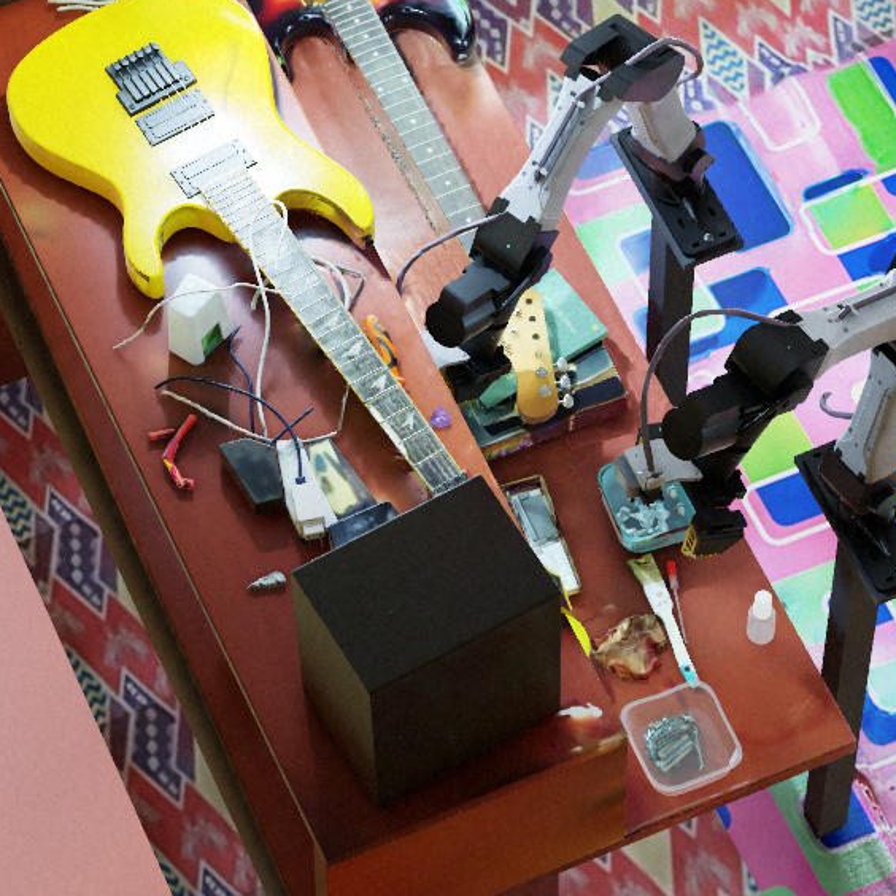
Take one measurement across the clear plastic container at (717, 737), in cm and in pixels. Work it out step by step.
Real size ≈ 11.9 cm
Opposite edges: (660, 692), (704, 784)
Size in the image = sqrt((704 - 660)^2 + (784 - 692)^2) = 102 px
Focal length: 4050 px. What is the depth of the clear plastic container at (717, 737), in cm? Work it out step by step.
Depth = focal length * real size / size in the image = 4050 * 11.9 / 102 = 472.5 cm
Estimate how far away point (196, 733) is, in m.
4.896
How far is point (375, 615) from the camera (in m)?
4.037
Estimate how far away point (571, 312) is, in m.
4.798
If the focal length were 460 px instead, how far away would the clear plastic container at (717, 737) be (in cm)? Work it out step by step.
Depth = focal length * real size / size in the image = 460 * 11.9 / 102 = 53.7 cm
